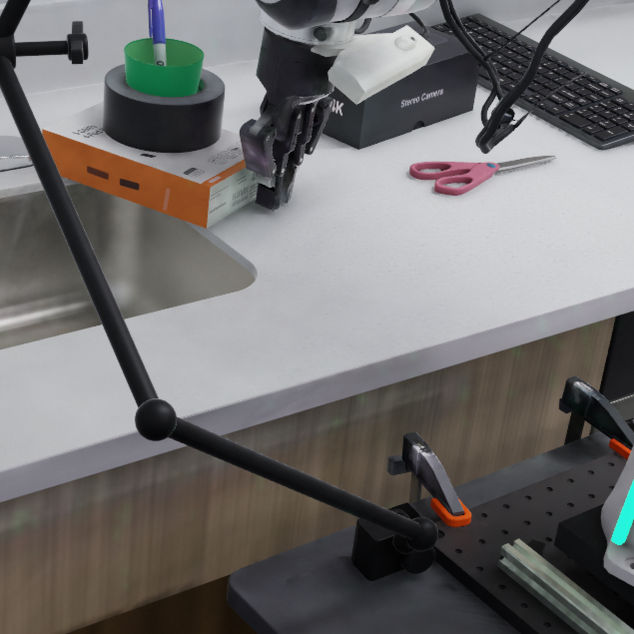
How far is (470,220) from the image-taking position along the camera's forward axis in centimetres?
159.7

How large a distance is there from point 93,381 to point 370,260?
0.34 meters

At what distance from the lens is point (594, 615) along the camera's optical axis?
1207mm

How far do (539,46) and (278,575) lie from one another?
0.46 m

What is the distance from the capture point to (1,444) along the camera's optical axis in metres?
1.18

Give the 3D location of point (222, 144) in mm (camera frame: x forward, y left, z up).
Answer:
(1587, 93, 169)

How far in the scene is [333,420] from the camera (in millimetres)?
1375

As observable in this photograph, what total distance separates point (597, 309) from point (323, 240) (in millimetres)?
261

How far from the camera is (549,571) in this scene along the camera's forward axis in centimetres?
125.0

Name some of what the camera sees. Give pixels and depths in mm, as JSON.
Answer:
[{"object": "scissors", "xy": [455, 171], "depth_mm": 1682}]

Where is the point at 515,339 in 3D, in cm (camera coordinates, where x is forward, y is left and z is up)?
(143.6, -17.6, -2.0)

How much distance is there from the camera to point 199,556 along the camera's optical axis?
1351 millimetres

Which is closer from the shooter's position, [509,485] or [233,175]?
[509,485]

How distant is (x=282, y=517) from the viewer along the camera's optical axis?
1392 millimetres

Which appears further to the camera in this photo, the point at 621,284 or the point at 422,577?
the point at 621,284

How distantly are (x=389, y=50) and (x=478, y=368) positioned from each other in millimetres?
298

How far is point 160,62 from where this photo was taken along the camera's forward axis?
1583 mm

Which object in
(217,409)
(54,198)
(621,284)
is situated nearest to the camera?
(54,198)
